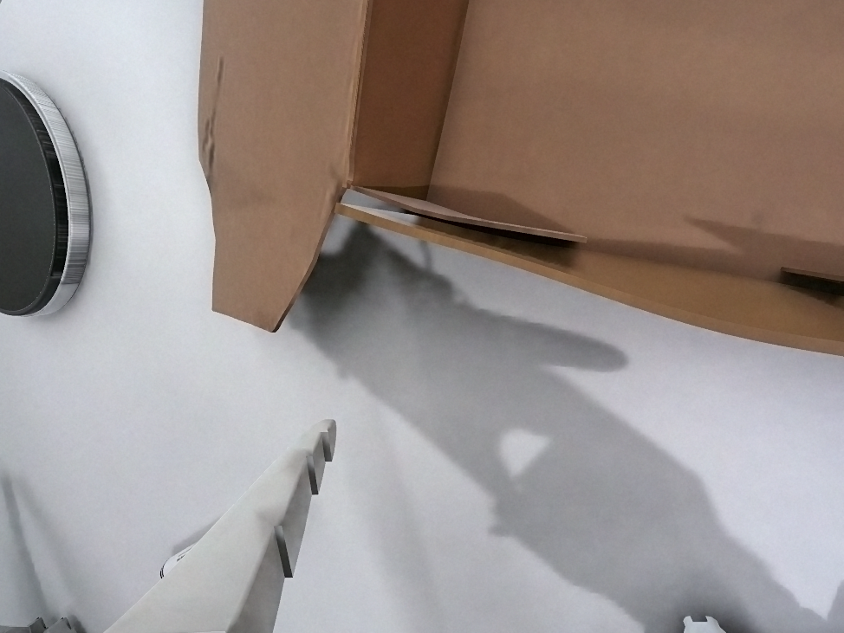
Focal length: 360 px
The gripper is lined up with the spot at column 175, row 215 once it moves 5 inches left and 2 inches up.
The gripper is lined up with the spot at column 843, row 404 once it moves 6 inches right and 0 inches up.
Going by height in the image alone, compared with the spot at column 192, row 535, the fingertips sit higher.
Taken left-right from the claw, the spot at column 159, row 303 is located 6 inches left.
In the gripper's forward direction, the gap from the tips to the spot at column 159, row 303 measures 5 inches.
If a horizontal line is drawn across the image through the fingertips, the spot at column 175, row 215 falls above it.
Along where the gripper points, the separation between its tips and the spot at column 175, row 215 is 5 inches.
